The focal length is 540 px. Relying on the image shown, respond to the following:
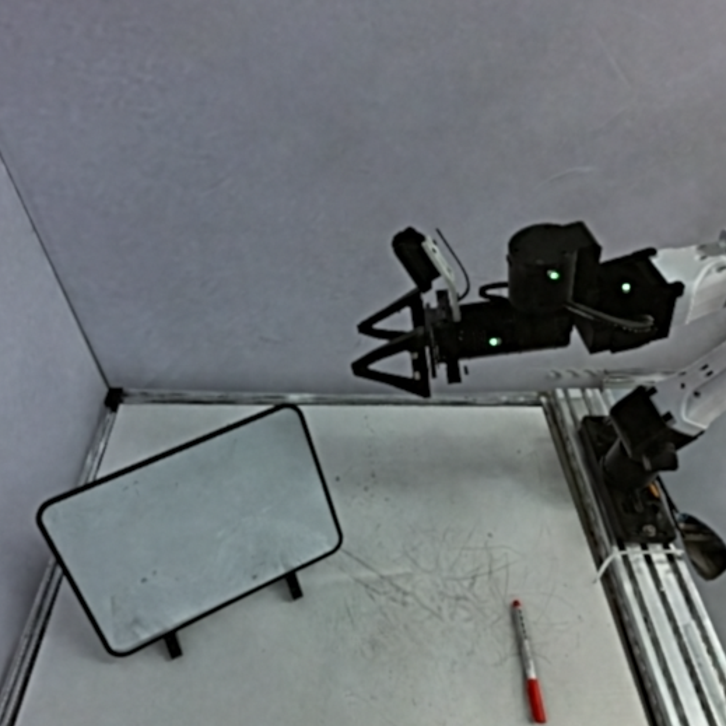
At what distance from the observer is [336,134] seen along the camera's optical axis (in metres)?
0.62

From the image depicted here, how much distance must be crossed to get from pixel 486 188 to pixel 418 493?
0.42 metres

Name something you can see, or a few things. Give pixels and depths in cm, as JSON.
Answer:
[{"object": "whiteboard", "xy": [214, 515], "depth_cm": 60.3}]

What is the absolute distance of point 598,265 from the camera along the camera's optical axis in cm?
48.2

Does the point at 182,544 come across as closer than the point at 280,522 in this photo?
Yes

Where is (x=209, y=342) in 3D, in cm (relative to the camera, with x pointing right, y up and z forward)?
(-24.5, 3.2, 83.7)

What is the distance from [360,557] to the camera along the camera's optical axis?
0.72 meters

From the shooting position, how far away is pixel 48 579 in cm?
67.6

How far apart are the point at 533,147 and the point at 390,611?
0.58m

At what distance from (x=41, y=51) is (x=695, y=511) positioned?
38.35 inches

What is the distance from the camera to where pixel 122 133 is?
592mm

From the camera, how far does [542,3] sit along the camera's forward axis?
54.4cm

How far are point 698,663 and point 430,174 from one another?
649mm

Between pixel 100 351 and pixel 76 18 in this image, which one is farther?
pixel 100 351

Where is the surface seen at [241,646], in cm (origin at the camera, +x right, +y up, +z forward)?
(-14.7, -34.1, 62.9)

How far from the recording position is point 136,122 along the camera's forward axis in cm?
58.5

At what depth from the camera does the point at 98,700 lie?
1.898ft

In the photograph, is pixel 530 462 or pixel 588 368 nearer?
pixel 530 462
